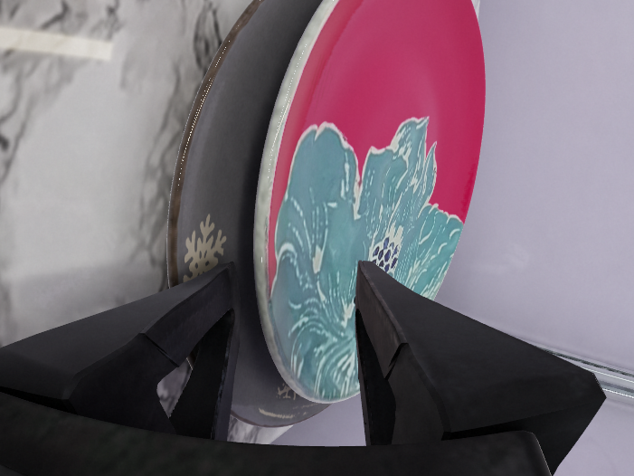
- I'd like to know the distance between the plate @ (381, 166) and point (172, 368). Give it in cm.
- 13.4 cm.
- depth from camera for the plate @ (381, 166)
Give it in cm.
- 17.3 cm.
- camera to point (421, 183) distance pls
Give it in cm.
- 22.0 cm.
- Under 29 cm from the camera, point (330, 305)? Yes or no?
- Yes.
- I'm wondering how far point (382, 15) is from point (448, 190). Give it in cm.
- 14.7 cm.
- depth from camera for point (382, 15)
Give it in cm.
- 12.9 cm.
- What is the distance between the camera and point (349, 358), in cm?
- 18.5 cm.
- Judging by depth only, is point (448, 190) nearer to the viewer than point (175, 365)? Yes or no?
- No.
